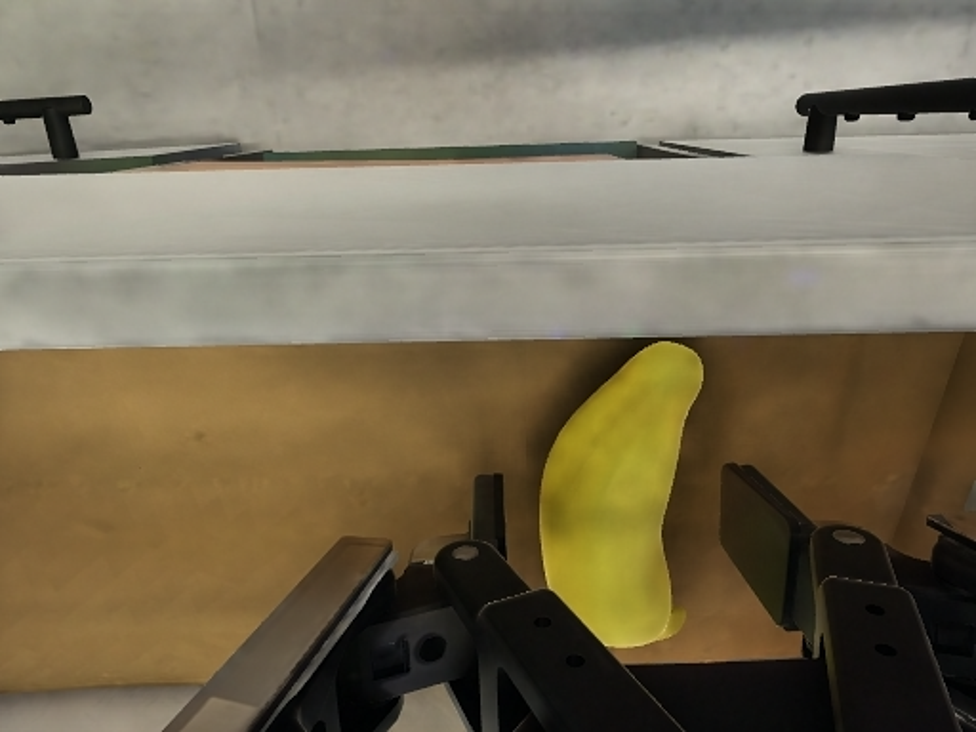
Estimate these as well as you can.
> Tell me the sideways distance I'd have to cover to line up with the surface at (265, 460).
9.0 centimeters to the left
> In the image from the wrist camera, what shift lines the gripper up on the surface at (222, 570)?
11.0 centimeters to the left, then 3.3 centimeters down
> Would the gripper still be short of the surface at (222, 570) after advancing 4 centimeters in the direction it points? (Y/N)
N
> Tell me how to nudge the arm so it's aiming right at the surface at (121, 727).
14.7 centimeters to the left, then 8.9 centimeters down
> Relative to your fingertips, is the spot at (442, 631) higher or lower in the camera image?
lower
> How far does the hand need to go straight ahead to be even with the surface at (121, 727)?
2.4 centimeters
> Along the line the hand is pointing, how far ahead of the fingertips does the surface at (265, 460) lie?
1.0 centimeters
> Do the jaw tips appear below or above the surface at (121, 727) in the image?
above
